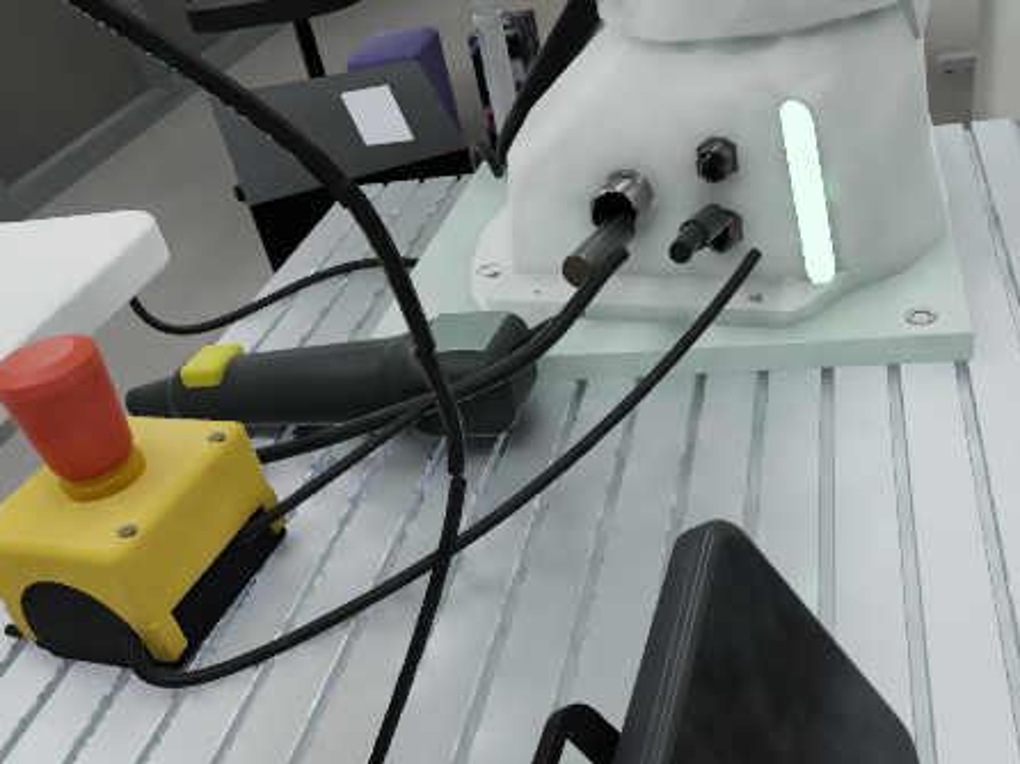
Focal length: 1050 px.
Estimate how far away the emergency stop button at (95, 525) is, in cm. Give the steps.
True size ≈ 8.8 cm
Endpoints: (30, 640), (158, 418)
Size in pixels = sqrt((158 - 30)^2 + (640 - 418)^2) = 256 px
Distance from the camera = focal length * true size / size in pixels = 1050 * 8.8 / 256 = 36.1 cm
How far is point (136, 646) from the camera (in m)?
0.338
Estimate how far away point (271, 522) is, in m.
0.378
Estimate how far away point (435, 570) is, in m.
0.237
